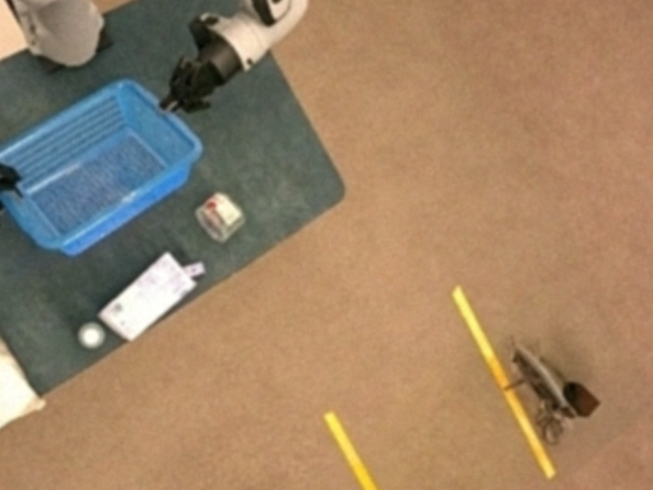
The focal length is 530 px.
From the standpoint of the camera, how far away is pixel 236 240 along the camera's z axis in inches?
51.50

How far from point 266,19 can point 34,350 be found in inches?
33.05

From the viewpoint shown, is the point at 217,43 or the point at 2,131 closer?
the point at 217,43

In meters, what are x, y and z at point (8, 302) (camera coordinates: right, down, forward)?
(-0.714, 0.123, 1.066)

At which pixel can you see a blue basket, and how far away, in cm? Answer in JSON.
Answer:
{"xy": [101, 219], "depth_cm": 84.7}

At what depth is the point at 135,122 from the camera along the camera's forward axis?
1074mm

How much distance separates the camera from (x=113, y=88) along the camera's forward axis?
3.332 feet

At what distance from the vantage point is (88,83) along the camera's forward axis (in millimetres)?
1209

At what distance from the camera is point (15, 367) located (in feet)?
3.383

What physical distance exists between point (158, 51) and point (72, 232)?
64.6 centimetres

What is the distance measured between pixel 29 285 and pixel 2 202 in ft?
1.032

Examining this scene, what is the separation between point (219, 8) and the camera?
54.01 inches

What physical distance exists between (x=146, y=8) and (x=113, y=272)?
0.651m

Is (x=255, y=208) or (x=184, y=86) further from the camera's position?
(x=255, y=208)

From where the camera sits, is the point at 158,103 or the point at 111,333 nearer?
the point at 158,103

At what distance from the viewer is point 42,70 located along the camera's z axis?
1169mm

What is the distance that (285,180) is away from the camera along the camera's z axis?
1.384 m

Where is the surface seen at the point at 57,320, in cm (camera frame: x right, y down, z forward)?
(-61.8, 16.9, 110.4)
